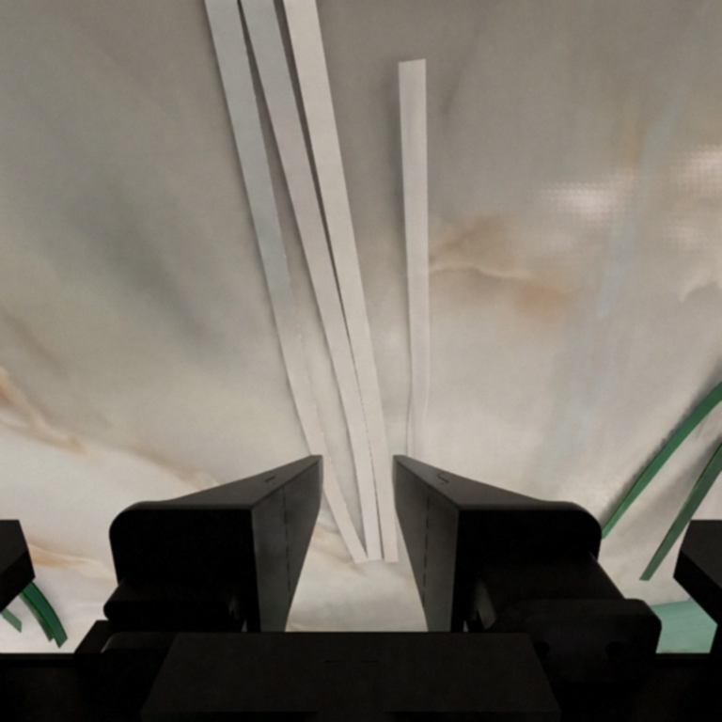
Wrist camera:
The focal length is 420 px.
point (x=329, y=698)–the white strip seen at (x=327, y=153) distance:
15.4 cm
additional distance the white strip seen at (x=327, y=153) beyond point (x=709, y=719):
8.7 cm
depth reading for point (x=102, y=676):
6.8 cm
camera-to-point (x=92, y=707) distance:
7.0 cm
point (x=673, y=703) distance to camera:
7.0 cm
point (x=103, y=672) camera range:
6.8 cm
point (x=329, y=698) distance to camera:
4.9 cm
